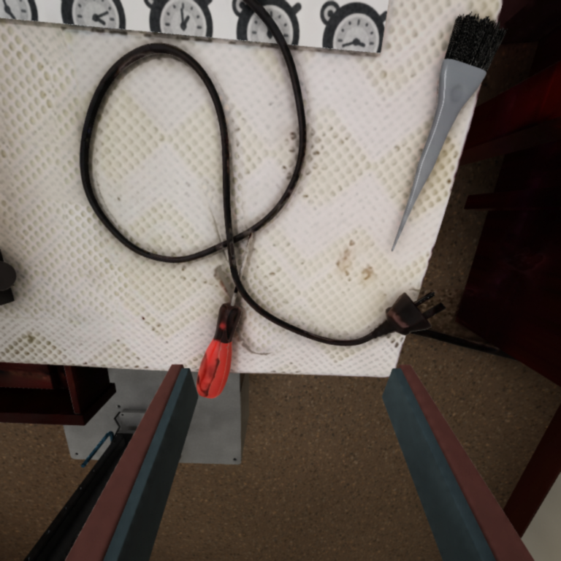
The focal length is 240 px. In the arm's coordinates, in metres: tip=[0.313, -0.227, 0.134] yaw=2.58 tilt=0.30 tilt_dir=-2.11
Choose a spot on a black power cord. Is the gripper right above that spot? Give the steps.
Black power cord: pixel (402, 316)
Spot straight below the gripper: (285, 285)
Offset right in the image: about 0.099 m
Offset up in the image: about -0.022 m
Image right, in the arm's axes = (cos(yaw), sin(yaw)) = (cos(2.58), sin(2.58)) = (-0.846, 0.533)
Image up, in the arm's axes = (-sin(yaw), cos(yaw)) = (-0.533, -0.846)
Move = offset right * image right + offset up * image up = 0.099 * (-0.846, 0.533) + (-0.022) * (-0.533, -0.846) = (-0.072, 0.071) m
New position = tip + move = (0.313, -0.227) + (-0.072, 0.071) = (0.241, -0.156) m
Distance to move = sqrt((-0.072)^2 + 0.071^2) = 0.101 m
Lined up (within 0.02 m)? 0.101 >= 0.02, so no
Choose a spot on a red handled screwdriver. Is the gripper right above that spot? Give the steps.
Red handled screwdriver: pixel (207, 380)
Spot straight below the gripper: (285, 285)
Offset right in the image: about -0.070 m
Offset up in the image: about -0.080 m
Image right, in the arm's axes = (cos(yaw), sin(yaw)) = (cos(2.58), sin(2.58)) = (-0.846, 0.533)
Image up, in the arm's axes = (-sin(yaw), cos(yaw)) = (-0.533, -0.846)
Move = offset right * image right + offset up * image up = -0.070 * (-0.846, 0.533) + (-0.080) * (-0.533, -0.846) = (0.102, 0.030) m
New position = tip + move = (0.313, -0.227) + (0.102, 0.030) = (0.415, -0.197) m
Distance to move = sqrt(0.102^2 + 0.030^2) = 0.106 m
Lined up (within 0.02 m)? 0.106 >= 0.02, so no
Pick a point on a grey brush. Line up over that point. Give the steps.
Grey brush: pixel (460, 67)
Spot straight below the gripper: (285, 285)
Offset right in the image: about 0.121 m
Offset up in the image: about 0.161 m
Image right, in the arm's axes = (cos(yaw), sin(yaw)) = (cos(2.58), sin(2.58)) = (-0.846, 0.533)
Image up, in the arm's axes = (-sin(yaw), cos(yaw)) = (-0.533, -0.846)
Move = offset right * image right + offset up * image up = 0.121 * (-0.846, 0.533) + 0.161 * (-0.533, -0.846) = (-0.188, -0.072) m
New position = tip + move = (0.313, -0.227) + (-0.188, -0.072) = (0.125, -0.299) m
Distance to move = sqrt((-0.188)^2 + (-0.072)^2) = 0.201 m
Lined up already (within 0.02 m)? 0.201 >= 0.02, so no
